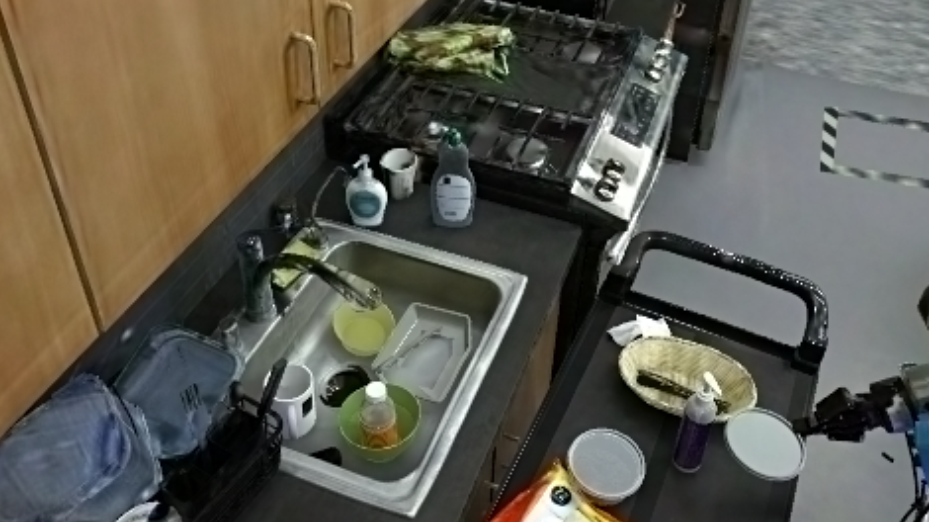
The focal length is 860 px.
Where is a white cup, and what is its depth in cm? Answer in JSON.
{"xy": [396, 167], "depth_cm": 190.1}
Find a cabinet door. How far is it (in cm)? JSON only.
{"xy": [180, 60], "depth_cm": 90.8}
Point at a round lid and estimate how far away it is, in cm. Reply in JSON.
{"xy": [765, 459], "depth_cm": 127.3}
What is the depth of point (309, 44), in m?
1.107
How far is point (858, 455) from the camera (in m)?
2.384
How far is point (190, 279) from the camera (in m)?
1.562
